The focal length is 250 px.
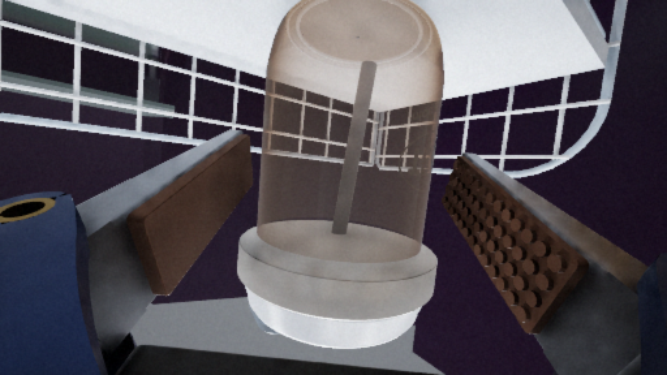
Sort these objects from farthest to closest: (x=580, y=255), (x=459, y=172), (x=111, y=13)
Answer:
(x=111, y=13), (x=459, y=172), (x=580, y=255)

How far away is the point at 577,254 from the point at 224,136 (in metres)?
0.09

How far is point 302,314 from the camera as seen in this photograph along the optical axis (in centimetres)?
7.3

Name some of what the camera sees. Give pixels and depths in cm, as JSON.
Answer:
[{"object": "translucent brown cup", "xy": [356, 245], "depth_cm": 7.6}]

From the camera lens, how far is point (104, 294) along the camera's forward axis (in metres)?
0.04

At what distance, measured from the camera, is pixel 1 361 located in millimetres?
18

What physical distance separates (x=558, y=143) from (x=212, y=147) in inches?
6.35

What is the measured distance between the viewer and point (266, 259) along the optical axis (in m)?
0.08

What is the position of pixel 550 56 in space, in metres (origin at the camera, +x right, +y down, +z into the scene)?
(0.095, -0.057, 0.109)

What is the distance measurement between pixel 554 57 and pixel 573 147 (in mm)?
45

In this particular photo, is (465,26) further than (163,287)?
Yes

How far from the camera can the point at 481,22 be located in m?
0.09

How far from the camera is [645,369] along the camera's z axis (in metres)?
0.03

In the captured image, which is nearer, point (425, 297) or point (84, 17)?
point (425, 297)

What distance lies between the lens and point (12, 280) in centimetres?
2.4

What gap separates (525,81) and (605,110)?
0.121 ft

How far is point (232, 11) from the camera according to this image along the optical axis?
9.9cm

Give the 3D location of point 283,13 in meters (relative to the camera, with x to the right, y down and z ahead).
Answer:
(-0.019, -0.068, 0.097)
